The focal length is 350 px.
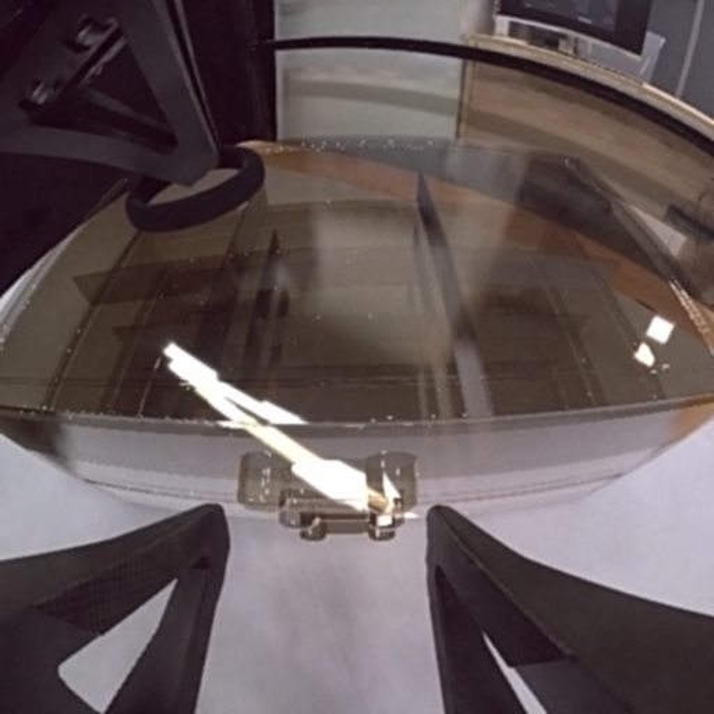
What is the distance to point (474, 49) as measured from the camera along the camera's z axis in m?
0.602

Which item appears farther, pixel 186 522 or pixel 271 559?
pixel 271 559

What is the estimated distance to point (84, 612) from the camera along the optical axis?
2.7cm

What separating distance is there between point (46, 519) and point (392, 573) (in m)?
0.188

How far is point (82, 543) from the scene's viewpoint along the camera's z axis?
125mm

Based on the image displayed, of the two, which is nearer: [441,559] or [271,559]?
[441,559]

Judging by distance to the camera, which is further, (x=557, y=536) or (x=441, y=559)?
(x=557, y=536)

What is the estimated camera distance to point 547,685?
22 mm

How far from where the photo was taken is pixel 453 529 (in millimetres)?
62

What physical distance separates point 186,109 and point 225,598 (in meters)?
0.179

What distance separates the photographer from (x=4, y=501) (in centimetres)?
13.1

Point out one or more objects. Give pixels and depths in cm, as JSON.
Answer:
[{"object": "black ring", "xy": [223, 195], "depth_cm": 8.4}]

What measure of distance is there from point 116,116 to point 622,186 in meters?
1.363

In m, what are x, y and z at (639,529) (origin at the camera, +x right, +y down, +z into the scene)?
(0.143, 0.087, 0.124)

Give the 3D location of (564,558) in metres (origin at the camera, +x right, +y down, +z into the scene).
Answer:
(0.093, 0.091, 0.123)

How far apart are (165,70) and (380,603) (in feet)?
0.639

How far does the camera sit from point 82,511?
13.5 centimetres

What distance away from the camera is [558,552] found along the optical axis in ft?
0.408
